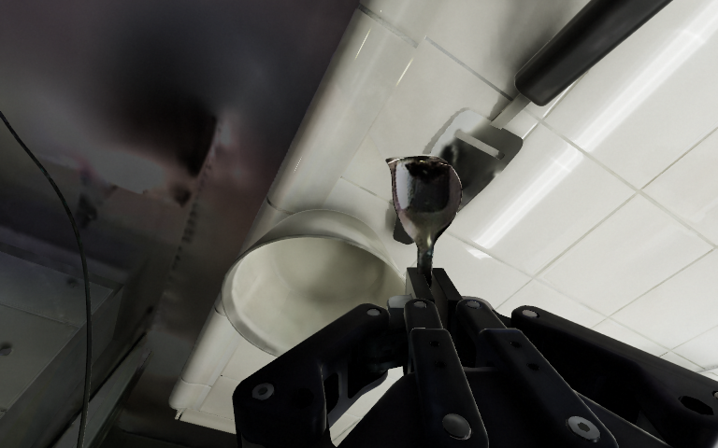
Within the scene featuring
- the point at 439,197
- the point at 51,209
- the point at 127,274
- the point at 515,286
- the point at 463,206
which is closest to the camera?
the point at 439,197

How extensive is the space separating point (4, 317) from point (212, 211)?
0.852 m

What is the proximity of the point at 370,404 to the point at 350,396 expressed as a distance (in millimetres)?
400

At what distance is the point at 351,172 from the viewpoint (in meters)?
0.254

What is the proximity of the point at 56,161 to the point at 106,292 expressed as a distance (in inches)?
23.80

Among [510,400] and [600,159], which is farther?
[600,159]

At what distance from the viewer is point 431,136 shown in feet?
0.777

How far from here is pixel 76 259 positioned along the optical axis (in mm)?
1548

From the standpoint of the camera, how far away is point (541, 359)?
3.33 inches

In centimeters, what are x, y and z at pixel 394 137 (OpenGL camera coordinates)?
(2.6, 6.4, -23.8)

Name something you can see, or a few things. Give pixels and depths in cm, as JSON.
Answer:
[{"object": "black handled utensil", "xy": [570, 49], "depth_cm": 17.5}, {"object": "spoon", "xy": [423, 218], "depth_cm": 15.6}]

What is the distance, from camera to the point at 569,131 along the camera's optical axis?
23.3cm

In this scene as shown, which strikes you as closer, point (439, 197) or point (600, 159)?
point (439, 197)

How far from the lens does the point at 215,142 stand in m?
1.207

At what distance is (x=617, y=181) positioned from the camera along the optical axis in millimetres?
255

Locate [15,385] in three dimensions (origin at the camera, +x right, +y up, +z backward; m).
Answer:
(-1.187, -0.560, -1.112)

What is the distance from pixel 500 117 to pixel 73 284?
1.836m

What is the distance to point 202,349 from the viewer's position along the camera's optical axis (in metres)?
0.383
